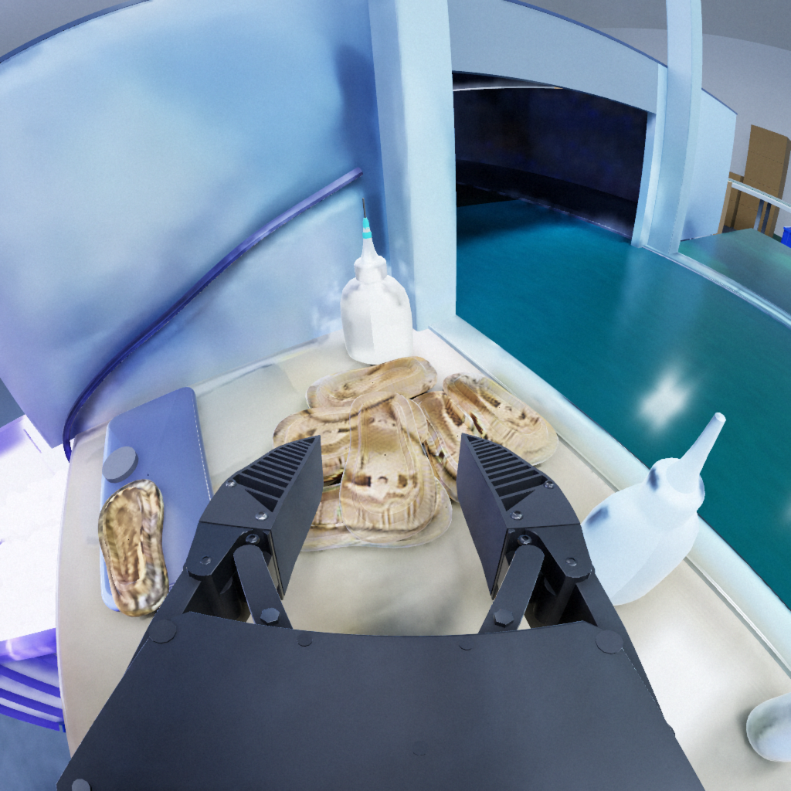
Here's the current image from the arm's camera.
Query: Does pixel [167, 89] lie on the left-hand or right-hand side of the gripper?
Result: left
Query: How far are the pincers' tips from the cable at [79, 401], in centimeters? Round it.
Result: 24 centimeters
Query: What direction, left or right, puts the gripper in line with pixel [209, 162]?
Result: left
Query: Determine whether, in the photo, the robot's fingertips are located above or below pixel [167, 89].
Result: below
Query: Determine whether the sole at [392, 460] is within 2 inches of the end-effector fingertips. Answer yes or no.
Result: yes
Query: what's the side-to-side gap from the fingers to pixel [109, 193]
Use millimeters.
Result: left 176 millimeters
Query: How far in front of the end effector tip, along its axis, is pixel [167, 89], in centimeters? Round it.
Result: 6 centimeters
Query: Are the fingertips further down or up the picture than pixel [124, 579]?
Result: up
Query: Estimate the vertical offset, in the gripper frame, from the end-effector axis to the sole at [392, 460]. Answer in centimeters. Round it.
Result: down 1 centimeter
